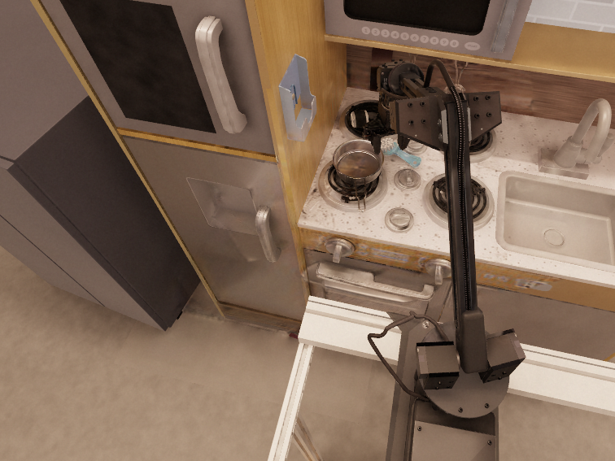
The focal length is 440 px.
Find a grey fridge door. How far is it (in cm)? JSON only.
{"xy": [232, 223], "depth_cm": 89.7}
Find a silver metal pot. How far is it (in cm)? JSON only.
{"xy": [360, 157], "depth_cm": 87.3}
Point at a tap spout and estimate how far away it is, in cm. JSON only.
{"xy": [603, 110], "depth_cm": 71.9}
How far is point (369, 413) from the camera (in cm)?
116.3
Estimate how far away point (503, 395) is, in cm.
46.4
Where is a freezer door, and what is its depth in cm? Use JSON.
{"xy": [136, 66], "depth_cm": 57.9}
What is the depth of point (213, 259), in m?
1.01
